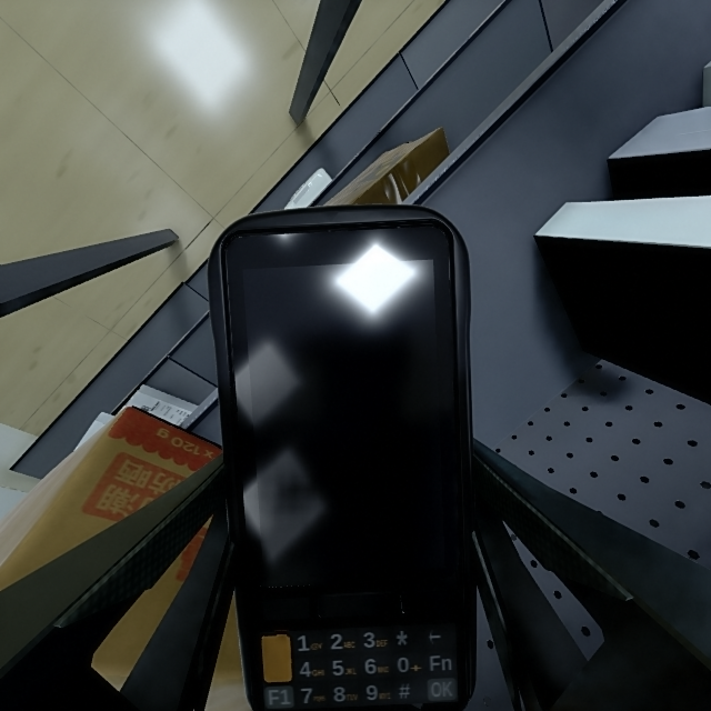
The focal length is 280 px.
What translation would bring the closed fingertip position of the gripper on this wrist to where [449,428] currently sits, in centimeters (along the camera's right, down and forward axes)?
(2.8, -1.3, -1.8)

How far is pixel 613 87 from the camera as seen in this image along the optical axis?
0.617 feet

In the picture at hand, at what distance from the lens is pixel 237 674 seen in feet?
0.46

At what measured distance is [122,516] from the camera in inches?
5.71

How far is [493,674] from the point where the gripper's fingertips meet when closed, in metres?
0.31

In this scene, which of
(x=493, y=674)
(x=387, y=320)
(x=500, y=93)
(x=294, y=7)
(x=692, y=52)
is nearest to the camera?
(x=387, y=320)

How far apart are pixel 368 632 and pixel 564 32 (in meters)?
0.95

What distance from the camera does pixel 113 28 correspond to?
0.79 meters

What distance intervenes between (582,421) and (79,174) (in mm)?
1425

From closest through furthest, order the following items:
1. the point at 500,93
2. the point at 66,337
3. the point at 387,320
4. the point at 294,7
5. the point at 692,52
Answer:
the point at 387,320, the point at 692,52, the point at 500,93, the point at 294,7, the point at 66,337

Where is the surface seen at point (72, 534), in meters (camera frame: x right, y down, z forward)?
(-0.126, 0.080, 0.126)

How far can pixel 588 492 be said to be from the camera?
10.83 inches

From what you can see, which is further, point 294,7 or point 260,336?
point 294,7

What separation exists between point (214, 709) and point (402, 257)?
0.773ft

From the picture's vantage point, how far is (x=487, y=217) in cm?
20.3

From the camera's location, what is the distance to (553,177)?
20.4 centimetres

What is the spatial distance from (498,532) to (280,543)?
0.06 metres

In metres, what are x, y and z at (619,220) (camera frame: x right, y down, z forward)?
(0.162, -0.083, 0.175)

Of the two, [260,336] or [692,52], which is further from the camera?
[692,52]

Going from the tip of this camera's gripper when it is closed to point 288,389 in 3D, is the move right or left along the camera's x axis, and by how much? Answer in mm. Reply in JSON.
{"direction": "left", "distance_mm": 17}

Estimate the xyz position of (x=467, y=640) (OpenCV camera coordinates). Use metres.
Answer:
(0.032, 0.082, 0.082)

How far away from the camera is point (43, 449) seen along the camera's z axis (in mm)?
1099

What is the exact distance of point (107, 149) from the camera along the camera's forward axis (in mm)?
895

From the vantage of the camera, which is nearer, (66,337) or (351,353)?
(351,353)

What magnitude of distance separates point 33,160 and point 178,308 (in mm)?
564

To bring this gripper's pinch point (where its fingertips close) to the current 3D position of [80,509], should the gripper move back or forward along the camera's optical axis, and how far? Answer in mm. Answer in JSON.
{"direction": "forward", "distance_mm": 37}

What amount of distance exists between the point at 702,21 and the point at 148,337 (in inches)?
51.10
